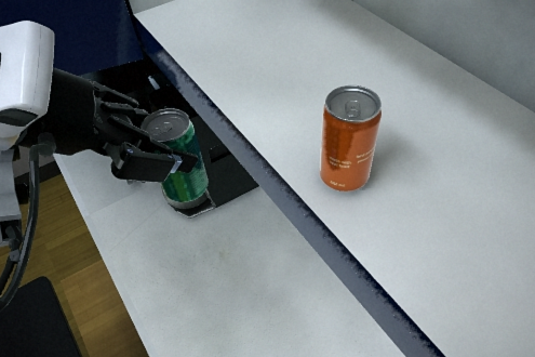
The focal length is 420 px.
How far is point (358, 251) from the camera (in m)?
0.428
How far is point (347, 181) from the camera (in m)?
0.454
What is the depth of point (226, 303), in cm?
109.9
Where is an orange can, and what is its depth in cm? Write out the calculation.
Pixel: (337, 157)
Edges: (347, 191), (353, 85)
Size in the image = sqrt((353 - 347)**2 + (191 - 85)**2) = 106 px
Real size ~ 11.2 cm
Distance = focal length * real size / size in the image = 420 * 11.2 / 106 = 44.4 cm
